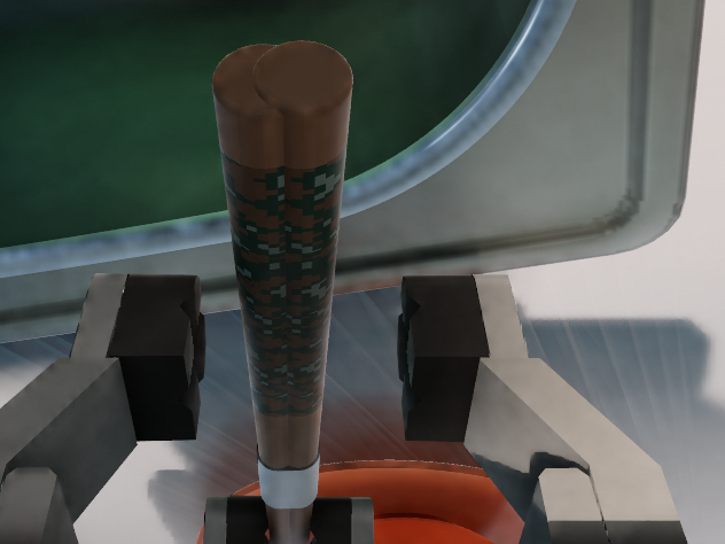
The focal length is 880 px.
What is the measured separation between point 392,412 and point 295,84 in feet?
1.095

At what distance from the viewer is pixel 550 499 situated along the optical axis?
0.096 meters

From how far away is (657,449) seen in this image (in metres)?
0.439

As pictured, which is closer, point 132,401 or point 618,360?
point 132,401

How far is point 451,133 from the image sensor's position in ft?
0.898

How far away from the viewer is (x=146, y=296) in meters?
0.117

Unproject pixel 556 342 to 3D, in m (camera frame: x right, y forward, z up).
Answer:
(0.079, 0.364, -0.028)

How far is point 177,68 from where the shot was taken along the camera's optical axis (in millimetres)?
351

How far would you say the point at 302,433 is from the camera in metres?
0.150

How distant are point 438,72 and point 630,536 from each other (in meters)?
0.213

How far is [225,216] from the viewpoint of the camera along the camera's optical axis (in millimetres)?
304

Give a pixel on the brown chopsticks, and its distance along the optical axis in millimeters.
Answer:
(306, 111), 80 millimeters

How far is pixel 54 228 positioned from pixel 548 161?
0.177 metres

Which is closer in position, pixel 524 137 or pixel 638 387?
pixel 524 137

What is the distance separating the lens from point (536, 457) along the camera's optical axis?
0.108 meters

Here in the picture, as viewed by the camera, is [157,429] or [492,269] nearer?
[157,429]

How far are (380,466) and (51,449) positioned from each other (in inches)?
11.22

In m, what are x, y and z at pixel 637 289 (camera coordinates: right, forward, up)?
(0.103, 0.338, -0.006)
